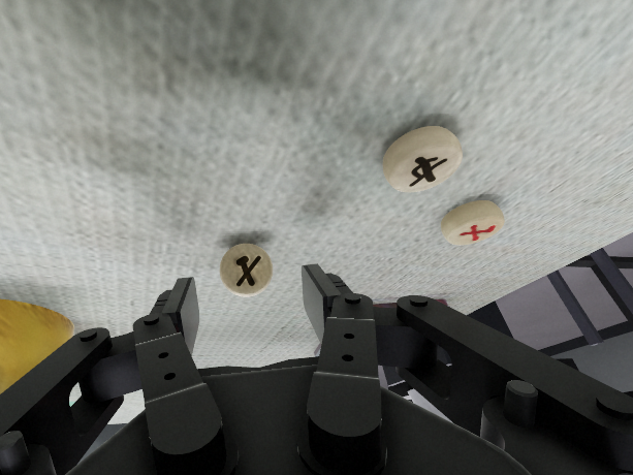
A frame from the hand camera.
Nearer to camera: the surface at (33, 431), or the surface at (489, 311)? The surface at (33, 431).
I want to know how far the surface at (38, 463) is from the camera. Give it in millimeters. 61 mm.
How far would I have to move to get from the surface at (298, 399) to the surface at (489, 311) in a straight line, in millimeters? 614 mm.
